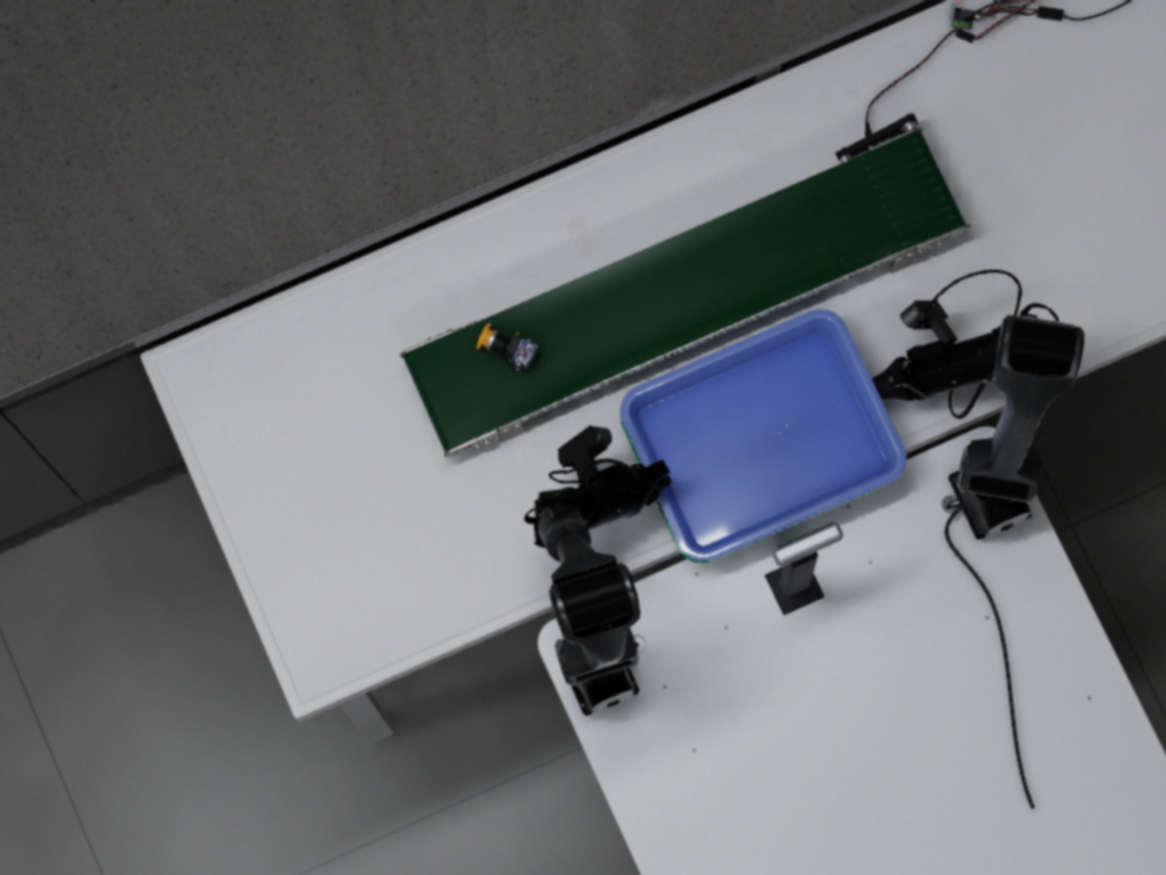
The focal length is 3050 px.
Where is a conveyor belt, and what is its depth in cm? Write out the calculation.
Position in the image: (460, 400)
Edges: (663, 240), (707, 342)
Apparent size = sqrt((707 - 663)^2 + (342 - 240)^2) = 111 px
True size: about 14.9 cm
Depth = focal length * true size / apparent size = 3050 * 14.9 / 111 = 409.4 cm
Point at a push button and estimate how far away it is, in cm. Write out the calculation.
Position in the image: (526, 354)
Edges: (481, 332), (533, 358)
Apparent size = sqrt((533 - 481)^2 + (358 - 332)^2) = 58 px
True size: about 7.6 cm
Depth = focal length * true size / apparent size = 3050 * 7.6 / 58 = 399.7 cm
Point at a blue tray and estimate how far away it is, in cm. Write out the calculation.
Position in the image: (737, 455)
Edges: (725, 347), (801, 521)
Apparent size = sqrt((801 - 725)^2 + (521 - 347)^2) = 190 px
True size: about 25.2 cm
Depth = focal length * true size / apparent size = 3050 * 25.2 / 190 = 404.5 cm
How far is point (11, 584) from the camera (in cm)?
483.7
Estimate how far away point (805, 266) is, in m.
4.025
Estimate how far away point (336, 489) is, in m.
4.072
